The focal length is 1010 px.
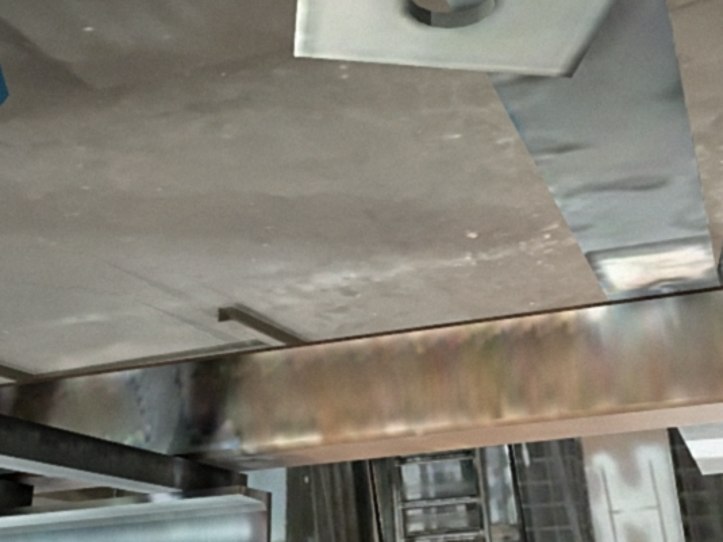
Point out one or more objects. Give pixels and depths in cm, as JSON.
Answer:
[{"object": "grey steel rail", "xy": [88, 525], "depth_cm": 36.9}]

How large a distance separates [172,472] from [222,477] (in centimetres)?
3.2

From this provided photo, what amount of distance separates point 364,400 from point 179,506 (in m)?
0.071

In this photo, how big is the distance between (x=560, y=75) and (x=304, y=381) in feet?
0.620

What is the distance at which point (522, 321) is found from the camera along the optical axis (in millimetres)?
316

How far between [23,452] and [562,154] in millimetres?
156

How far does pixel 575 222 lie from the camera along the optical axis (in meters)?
0.247

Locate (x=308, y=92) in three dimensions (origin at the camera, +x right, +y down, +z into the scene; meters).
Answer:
(-0.096, -0.332, 1.857)

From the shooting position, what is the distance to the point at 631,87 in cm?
18.2

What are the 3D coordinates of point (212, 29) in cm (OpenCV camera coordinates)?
(-24.4, -40.0, 165.3)

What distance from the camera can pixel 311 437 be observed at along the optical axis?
33.2cm

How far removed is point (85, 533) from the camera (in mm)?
369

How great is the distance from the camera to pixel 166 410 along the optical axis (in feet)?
1.167

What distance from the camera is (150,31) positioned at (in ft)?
5.449

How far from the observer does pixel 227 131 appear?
6.583 ft
